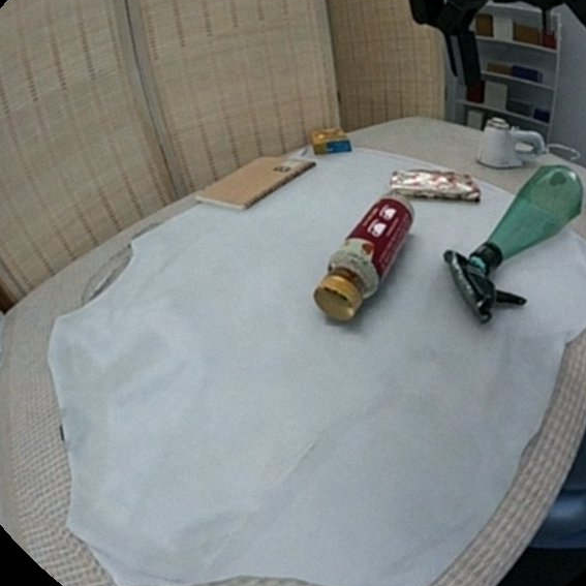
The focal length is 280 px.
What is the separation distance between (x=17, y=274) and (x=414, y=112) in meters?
1.348

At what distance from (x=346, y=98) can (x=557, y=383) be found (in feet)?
4.108

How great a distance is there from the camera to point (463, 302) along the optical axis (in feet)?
0.800

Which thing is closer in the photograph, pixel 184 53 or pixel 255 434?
pixel 255 434

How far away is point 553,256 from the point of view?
25.2cm

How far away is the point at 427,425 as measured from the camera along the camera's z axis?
0.578 ft

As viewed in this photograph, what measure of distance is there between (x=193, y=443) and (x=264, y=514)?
79mm

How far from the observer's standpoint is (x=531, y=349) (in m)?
0.188

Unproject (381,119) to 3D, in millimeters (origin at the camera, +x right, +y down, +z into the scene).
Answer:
(363, -719, 964)

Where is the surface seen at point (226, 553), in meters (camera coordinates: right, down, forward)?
(-0.050, 0.182, 0.132)

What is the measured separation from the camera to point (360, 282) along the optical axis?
0.774 feet

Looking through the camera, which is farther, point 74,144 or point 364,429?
point 74,144

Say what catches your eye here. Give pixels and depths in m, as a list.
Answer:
- red bottle (372, 246): 0.246 m
- white garment steamer (492, 141): 0.413 m
- brown spiral notebook (252, 186): 0.488 m
- silver foil packet (424, 187): 0.376 m
- translucent green container (546, 211): 0.225 m
- yellow box (337, 144): 0.562 m

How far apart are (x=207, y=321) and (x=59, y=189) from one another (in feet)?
1.621

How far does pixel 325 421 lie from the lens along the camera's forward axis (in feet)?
0.645

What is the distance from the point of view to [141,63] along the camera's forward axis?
40.2 cm

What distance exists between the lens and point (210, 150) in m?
0.609

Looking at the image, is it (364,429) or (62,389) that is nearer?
(364,429)
